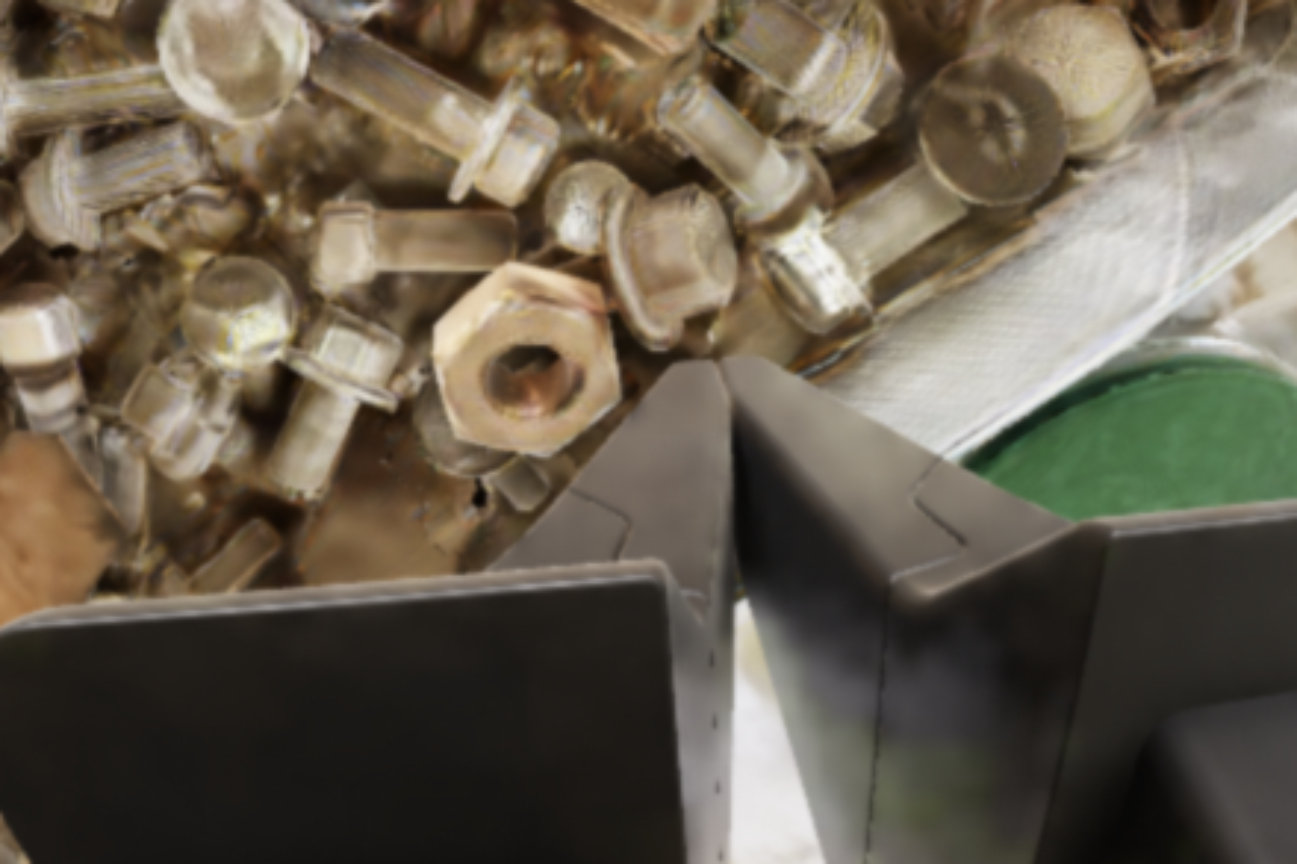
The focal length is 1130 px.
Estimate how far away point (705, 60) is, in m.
0.114
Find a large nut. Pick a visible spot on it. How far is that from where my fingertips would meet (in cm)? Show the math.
Where the fingertips would meet: pixel (715, 412), depth ≈ 11.1 cm
Large nut: pixel (576, 405), depth ≈ 12.5 cm
Ahead = object depth - fingertip depth = 12.5 - 11.1 = 1.4 cm
Right of the fingertips ≈ -1.5 cm
Down from the fingertips ≈ -0.2 cm
Straight-line distance = sqrt(ahead^2 + right^2 + down^2) = sqrt(1.4^2 + (-1.5)^2 + (-0.2)^2) = 2.1 cm
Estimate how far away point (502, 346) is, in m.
0.118
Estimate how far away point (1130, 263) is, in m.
0.110
